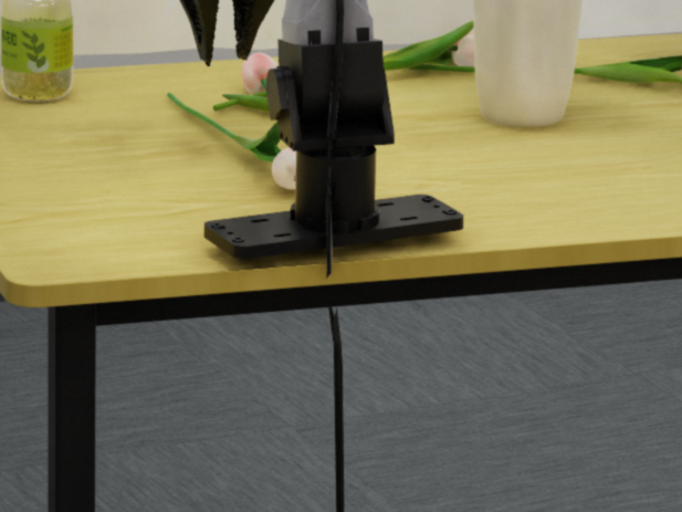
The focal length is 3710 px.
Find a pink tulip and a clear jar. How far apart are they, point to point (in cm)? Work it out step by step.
Pink tulip: at (285, 162), depth ≈ 303.2 cm
Clear jar: at (30, 30), depth ≈ 326.1 cm
Difference in the image plane ≈ 26.0 cm
Depth difference = 326.1 − 303.2 = 22.9 cm
Distance = √(difference in the image plane² + depth difference²) = √(26.0² + 22.9²) = 34.6 cm
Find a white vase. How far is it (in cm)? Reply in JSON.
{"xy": [536, 53], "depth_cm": 321.9}
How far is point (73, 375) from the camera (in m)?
2.88
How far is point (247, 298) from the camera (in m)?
2.91
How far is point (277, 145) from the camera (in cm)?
317.6
